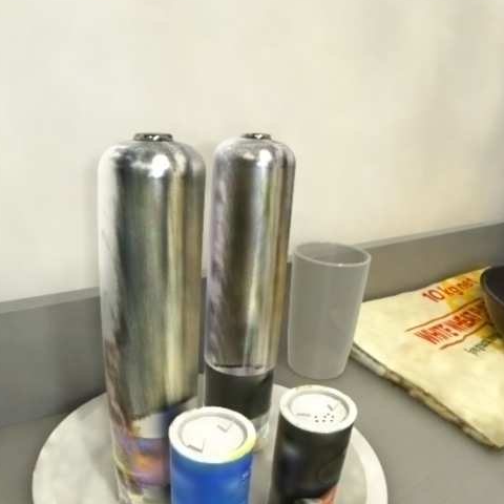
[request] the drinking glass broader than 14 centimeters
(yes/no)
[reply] No
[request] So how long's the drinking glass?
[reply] 13 centimeters
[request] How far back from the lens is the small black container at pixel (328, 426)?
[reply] 21 centimeters
